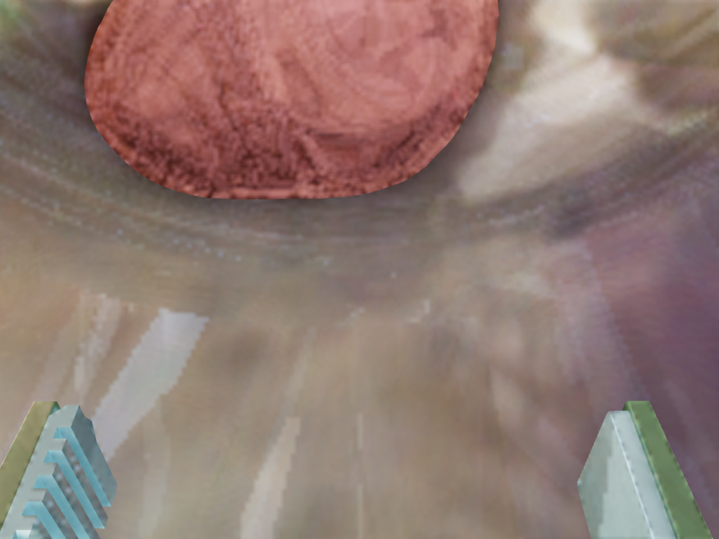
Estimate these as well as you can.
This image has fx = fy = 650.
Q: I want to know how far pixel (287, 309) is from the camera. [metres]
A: 0.306 m
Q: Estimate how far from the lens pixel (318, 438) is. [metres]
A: 0.255 m
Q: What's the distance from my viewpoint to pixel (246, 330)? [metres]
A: 0.292 m
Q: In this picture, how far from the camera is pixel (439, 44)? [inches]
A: 9.3 in
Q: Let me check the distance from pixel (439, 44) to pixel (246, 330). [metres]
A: 0.146 m
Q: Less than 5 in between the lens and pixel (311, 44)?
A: no
